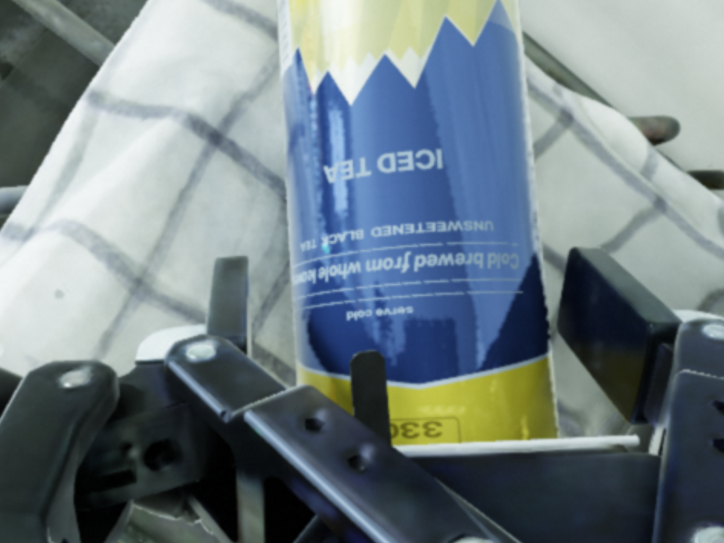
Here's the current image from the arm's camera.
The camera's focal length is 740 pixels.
the spot at pixel (347, 284) z distance from camera (cm): 14.8
the spot at pixel (416, 508) z distance from camera (cm): 8.0
the spot at pixel (310, 52) z distance from camera (cm): 15.8
the spot at pixel (422, 523) z distance from camera (cm): 7.8
